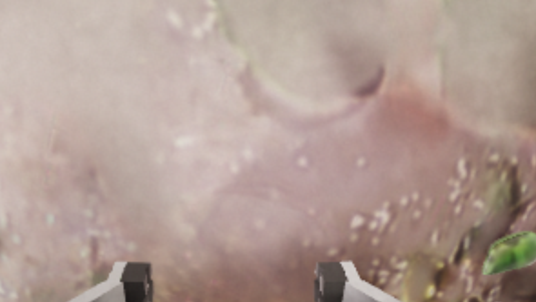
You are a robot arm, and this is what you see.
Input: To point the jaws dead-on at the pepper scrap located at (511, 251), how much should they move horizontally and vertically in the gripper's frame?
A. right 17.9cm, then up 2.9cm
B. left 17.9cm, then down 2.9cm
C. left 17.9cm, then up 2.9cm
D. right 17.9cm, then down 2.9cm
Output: D
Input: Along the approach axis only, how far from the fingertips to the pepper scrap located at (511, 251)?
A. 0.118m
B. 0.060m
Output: B
